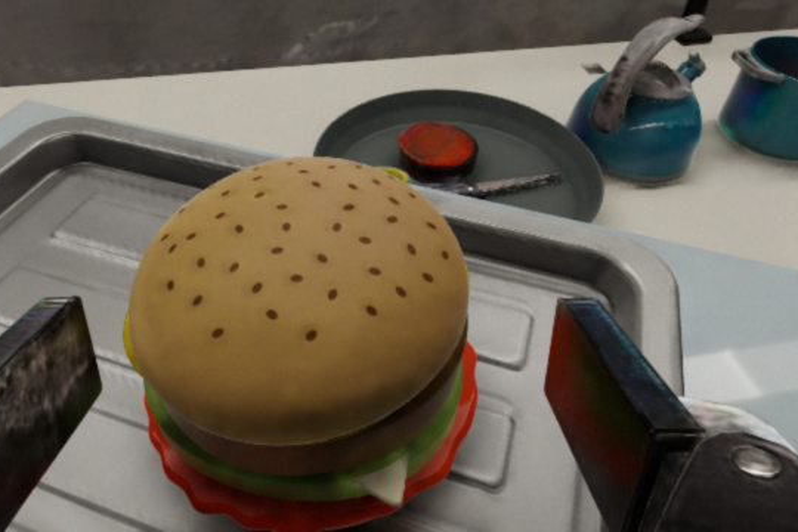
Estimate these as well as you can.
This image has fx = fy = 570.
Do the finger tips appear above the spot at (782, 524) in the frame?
Yes.

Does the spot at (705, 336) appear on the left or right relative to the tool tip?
Right, no doubt.

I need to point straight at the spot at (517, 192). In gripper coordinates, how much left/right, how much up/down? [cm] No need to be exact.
Go 15 cm right and 10 cm down.

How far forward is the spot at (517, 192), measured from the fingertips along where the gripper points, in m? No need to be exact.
0.39 m more.

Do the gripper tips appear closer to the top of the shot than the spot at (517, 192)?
No.

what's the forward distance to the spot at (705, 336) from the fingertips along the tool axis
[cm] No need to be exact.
3 cm forward.

